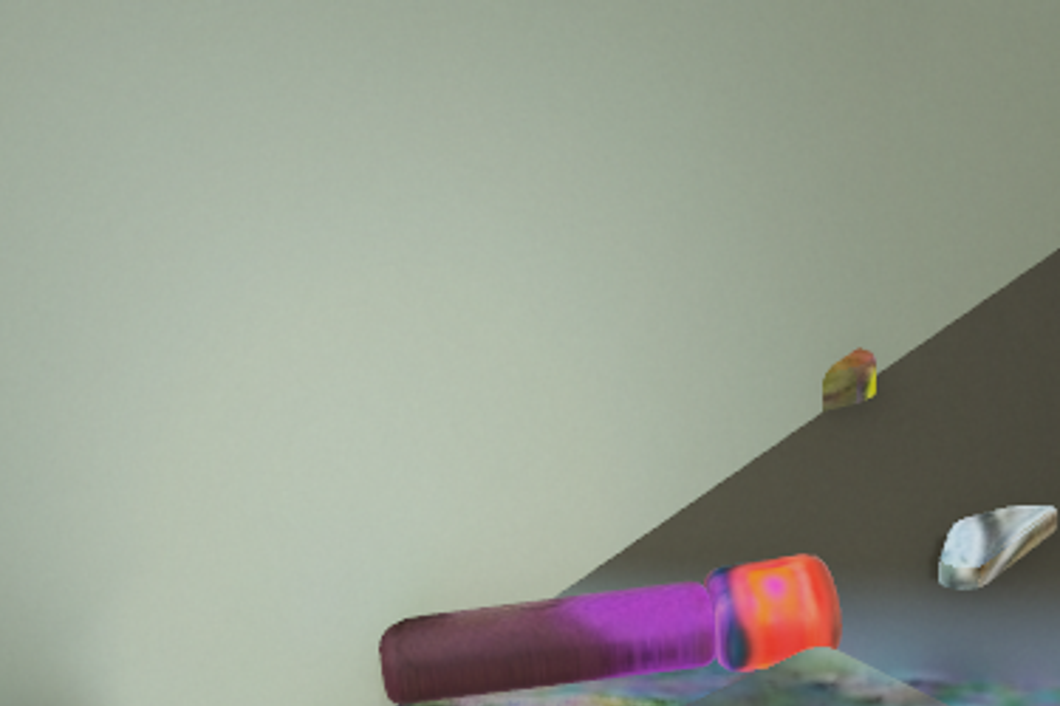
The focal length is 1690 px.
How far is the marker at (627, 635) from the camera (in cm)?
31.7
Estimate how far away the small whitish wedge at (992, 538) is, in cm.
37.2
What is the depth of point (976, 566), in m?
0.340
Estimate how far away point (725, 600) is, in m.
0.320
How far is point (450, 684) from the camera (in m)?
0.324
